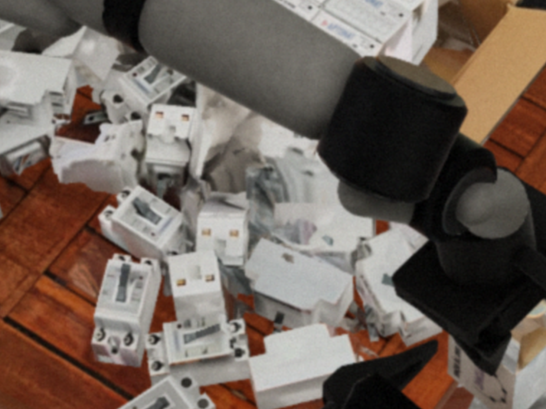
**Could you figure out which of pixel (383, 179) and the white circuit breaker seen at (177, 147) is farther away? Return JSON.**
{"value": "white circuit breaker seen at (177, 147)"}

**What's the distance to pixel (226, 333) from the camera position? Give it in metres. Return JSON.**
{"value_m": 1.46}

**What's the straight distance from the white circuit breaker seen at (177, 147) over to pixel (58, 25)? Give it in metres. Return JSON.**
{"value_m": 0.33}

